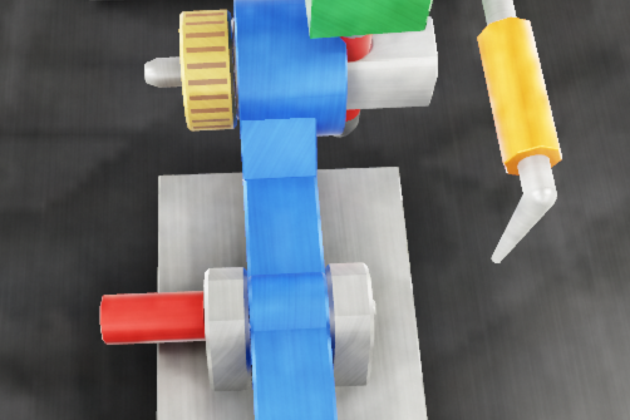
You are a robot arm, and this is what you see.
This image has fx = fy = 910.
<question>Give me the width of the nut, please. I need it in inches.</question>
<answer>0.5</answer>
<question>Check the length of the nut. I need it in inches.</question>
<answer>1.1</answer>
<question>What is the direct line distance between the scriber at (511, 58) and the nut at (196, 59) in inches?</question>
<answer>3.2</answer>
